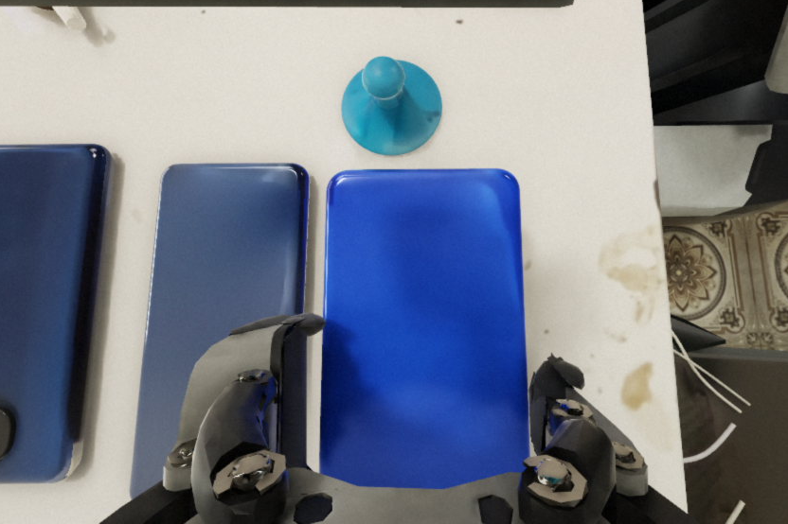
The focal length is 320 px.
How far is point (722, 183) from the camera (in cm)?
56.6
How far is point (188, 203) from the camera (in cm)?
16.3
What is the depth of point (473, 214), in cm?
12.4
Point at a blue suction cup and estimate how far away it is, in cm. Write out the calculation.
Location: (402, 114)
Edge pixels: (356, 142), (427, 72)
Apparent span = sqrt((427 - 356)^2 + (142 - 72)^2) = 100 px
Real span: about 5.6 cm
Depth = focal length * real span / apparent span = 320 * 5.6 / 100 = 17.9 cm
